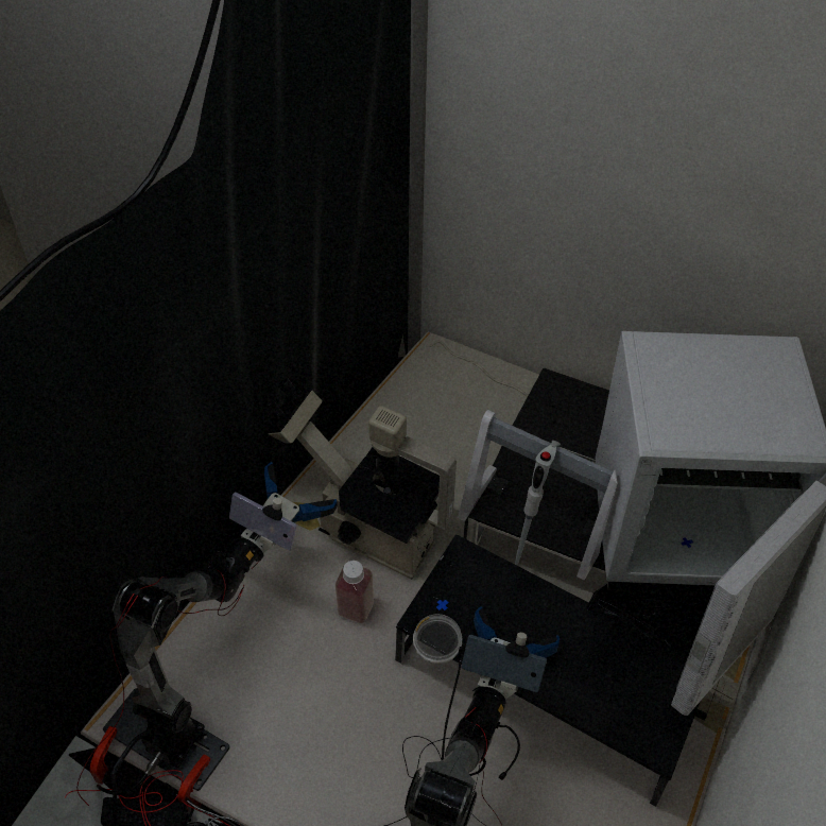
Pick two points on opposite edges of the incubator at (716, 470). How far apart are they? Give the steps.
Actual size ≈ 64.0 cm
Edges: (709, 689), (721, 334)
Apparent size = √((721 − 709)² + (689 − 334)²) = 355 px
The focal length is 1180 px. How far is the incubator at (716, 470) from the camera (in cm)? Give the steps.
Distance from the camera = focal length × actual size ÷ apparent size = 1180 × 64.0 ÷ 355 = 212.7 cm
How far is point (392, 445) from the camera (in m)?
2.255
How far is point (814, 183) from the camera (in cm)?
208.9
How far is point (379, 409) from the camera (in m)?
2.256
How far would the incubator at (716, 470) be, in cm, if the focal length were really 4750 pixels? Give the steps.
Distance from the camera = focal length × actual size ÷ apparent size = 4750 × 64.0 ÷ 355 = 856.3 cm
